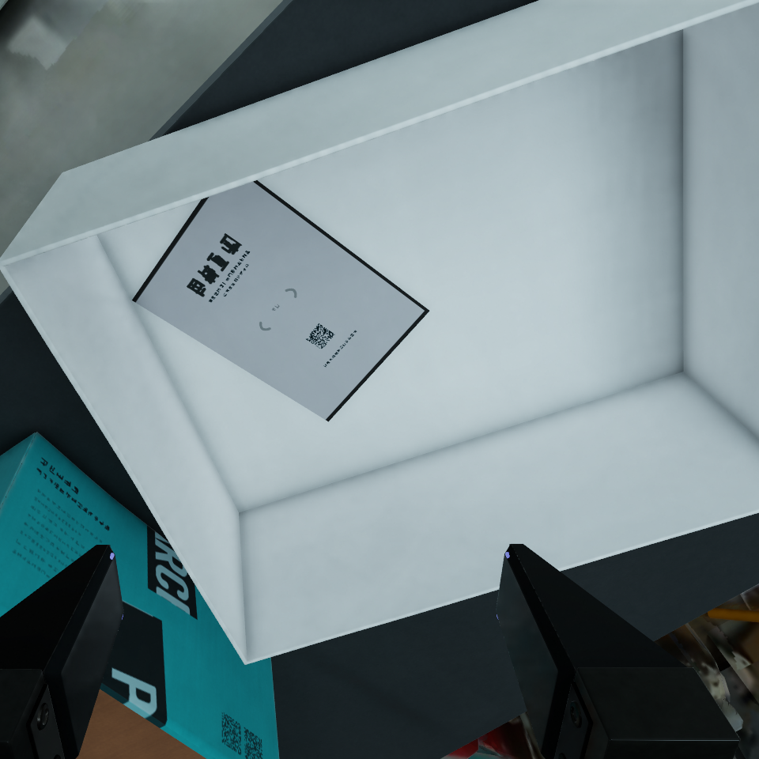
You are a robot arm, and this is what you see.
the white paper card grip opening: 111 millimeters
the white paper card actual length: 167 millimeters
